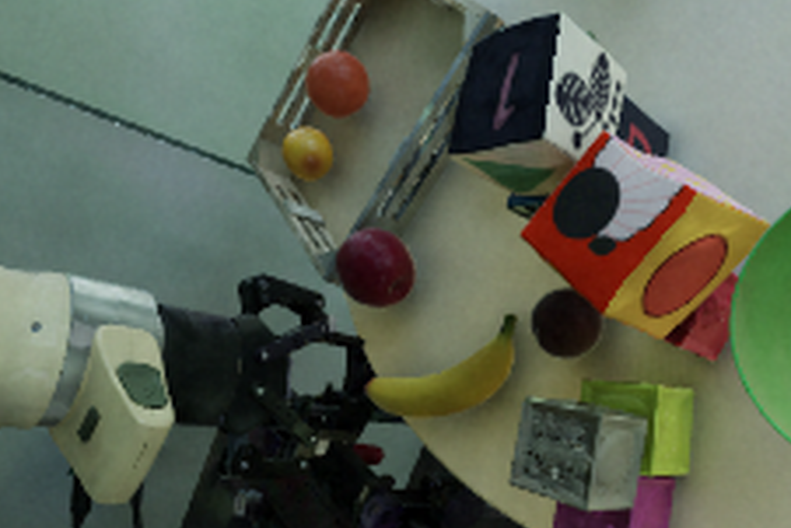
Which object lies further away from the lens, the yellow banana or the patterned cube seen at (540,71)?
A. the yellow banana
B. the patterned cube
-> A. the yellow banana
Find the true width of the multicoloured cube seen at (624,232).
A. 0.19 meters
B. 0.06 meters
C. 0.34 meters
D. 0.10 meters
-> D. 0.10 meters
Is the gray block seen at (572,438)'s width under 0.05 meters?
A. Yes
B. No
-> B. No
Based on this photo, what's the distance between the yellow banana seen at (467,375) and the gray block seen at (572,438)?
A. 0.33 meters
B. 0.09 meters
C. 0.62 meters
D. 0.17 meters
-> D. 0.17 meters
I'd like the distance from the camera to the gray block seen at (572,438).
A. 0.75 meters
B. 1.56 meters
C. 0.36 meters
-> C. 0.36 meters
